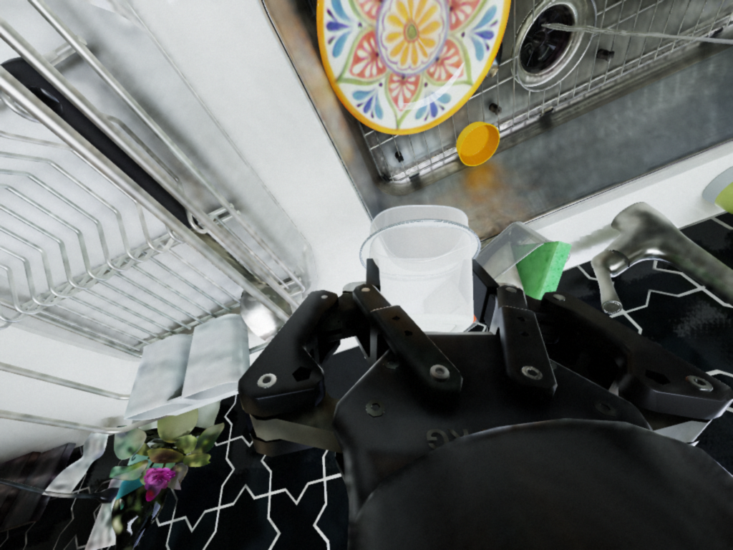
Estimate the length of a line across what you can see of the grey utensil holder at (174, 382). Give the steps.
Real size: about 15.1 cm
Opposite edges: (132, 389), (248, 348)
Size in the image = sqrt((248 - 132)^2 + (389 - 348)^2) = 123 px
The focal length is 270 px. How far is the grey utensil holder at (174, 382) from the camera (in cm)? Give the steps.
Distance from the camera = focal length * real size / size in the image = 270 * 15.1 / 123 = 33.1 cm
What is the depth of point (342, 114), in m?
0.428
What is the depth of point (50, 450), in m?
0.696
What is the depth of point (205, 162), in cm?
25.8
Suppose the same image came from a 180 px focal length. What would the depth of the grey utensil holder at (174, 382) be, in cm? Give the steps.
Distance from the camera = focal length * real size / size in the image = 180 * 15.1 / 123 = 22.1 cm
